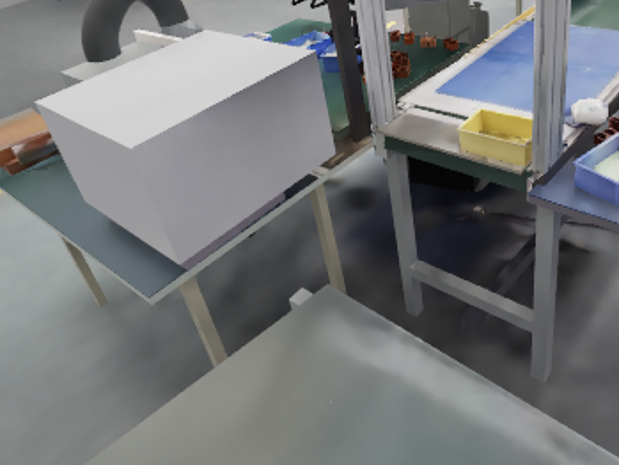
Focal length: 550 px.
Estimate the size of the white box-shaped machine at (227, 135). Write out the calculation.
Real span ≈ 55.6 cm
Edge pixels: (83, 197), (324, 95)
Span in the image = √((324 − 83)² + (197 − 95)²) = 262 px
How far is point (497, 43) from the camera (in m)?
1.690
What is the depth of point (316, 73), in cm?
113.8
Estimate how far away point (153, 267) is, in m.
1.112
